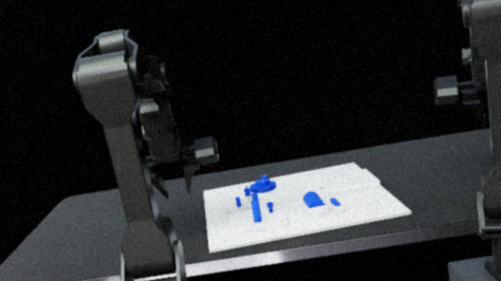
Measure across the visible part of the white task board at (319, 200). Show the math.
True size ~ 38.3 cm
Edges: (206, 222), (383, 188)
Apparent size = sqrt((383 - 206)**2 + (222 - 188)**2) = 180 px
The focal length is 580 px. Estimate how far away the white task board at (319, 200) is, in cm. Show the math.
Depth = focal length * true size / apparent size = 580 * 38.3 / 180 = 123.4 cm
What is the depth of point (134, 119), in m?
0.78
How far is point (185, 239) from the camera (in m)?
1.17
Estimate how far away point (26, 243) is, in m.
1.32
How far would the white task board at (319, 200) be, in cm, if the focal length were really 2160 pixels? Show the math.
Depth = focal length * true size / apparent size = 2160 * 38.3 / 180 = 459.6 cm
